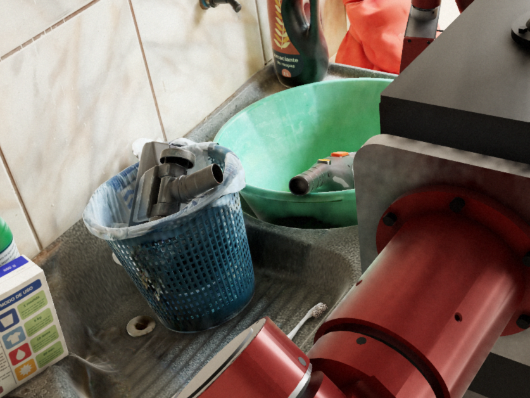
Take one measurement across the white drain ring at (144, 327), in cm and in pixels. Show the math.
Real size ≈ 5.1 cm
Opposite edges: (127, 332), (154, 319)
Size in pixels = √((154 − 127)² + (332 − 319)²) = 30 px
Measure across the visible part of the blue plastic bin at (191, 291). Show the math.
Real size ≈ 22.1 cm
Opposite edges: (131, 279), (238, 195)
Size in pixels = √((238 − 131)² + (279 − 195)²) = 136 px
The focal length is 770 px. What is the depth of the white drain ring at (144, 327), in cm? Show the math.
Distance = focal length × real size ÷ size in pixels = 770 × 5.1 ÷ 30 = 130.9 cm
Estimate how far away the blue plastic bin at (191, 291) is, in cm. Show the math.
Distance = focal length × real size ÷ size in pixels = 770 × 22.1 ÷ 136 = 125.1 cm
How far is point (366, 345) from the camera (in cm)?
49.9
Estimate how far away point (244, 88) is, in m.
1.64
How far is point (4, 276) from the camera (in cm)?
108.8
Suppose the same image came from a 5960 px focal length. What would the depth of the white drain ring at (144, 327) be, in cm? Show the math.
Distance = focal length × real size ÷ size in pixels = 5960 × 5.1 ÷ 30 = 1013.2 cm
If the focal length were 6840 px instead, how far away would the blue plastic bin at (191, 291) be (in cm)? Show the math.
Distance = focal length × real size ÷ size in pixels = 6840 × 22.1 ÷ 136 = 1111.5 cm
